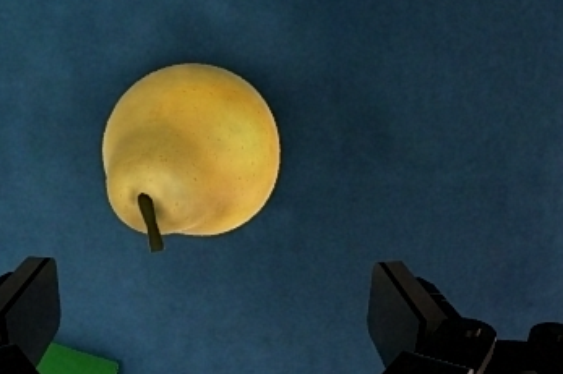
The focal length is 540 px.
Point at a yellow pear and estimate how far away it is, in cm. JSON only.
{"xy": [206, 162], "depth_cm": 18.5}
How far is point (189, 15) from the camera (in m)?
0.245
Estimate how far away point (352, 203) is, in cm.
26.9
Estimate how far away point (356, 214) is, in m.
0.271
